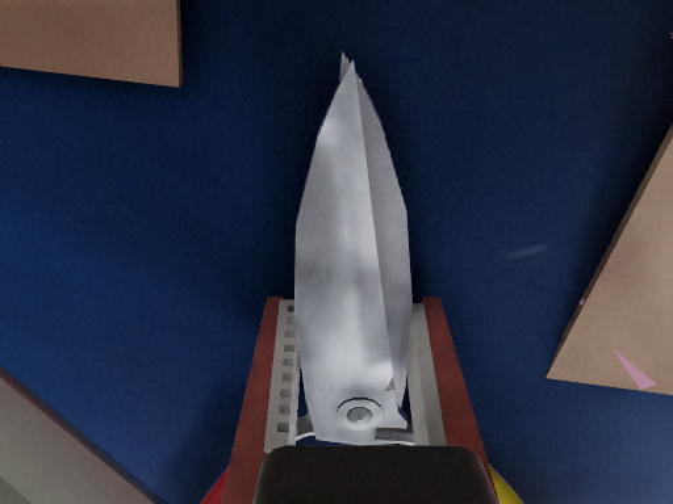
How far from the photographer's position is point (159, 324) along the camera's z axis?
0.161 metres

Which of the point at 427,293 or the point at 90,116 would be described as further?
the point at 427,293

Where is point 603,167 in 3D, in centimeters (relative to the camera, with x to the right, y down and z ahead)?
(5.4, -1.7, 13.5)

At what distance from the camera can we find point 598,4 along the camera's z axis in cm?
11.6

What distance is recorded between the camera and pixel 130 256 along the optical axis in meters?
0.149

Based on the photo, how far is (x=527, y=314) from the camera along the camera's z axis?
15.8cm

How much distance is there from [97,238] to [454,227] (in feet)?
0.256

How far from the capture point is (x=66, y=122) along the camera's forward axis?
129mm

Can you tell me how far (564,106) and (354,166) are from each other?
0.139 feet

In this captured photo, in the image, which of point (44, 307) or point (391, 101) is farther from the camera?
point (44, 307)

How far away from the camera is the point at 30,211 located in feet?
0.465

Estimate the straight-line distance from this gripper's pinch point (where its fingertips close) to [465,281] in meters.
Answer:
0.028

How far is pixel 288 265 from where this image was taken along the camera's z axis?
0.150 meters

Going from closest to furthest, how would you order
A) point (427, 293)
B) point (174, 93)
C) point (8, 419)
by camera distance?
point (174, 93) < point (427, 293) < point (8, 419)

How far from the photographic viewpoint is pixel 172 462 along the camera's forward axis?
0.632 ft

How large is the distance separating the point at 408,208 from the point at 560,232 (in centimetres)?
3.4

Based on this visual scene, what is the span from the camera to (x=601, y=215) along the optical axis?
0.464 ft

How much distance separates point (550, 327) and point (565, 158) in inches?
1.83

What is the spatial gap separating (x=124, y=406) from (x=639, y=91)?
14.5 cm

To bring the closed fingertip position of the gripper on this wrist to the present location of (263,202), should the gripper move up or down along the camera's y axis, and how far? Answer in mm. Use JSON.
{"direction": "up", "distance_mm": 29}

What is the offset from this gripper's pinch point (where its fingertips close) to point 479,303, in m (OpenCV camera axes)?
(0.030, -0.006, 0.003)

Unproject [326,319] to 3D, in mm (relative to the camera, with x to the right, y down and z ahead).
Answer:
(-2, 15, 142)

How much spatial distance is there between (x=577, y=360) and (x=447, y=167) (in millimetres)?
65

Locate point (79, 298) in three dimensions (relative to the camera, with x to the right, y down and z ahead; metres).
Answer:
(-0.060, 0.011, 0.156)

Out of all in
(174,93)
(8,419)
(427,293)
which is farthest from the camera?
(8,419)

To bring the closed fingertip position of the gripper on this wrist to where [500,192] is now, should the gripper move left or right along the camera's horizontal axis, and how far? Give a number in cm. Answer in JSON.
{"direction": "right", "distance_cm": 3.0}

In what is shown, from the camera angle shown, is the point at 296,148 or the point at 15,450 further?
the point at 15,450
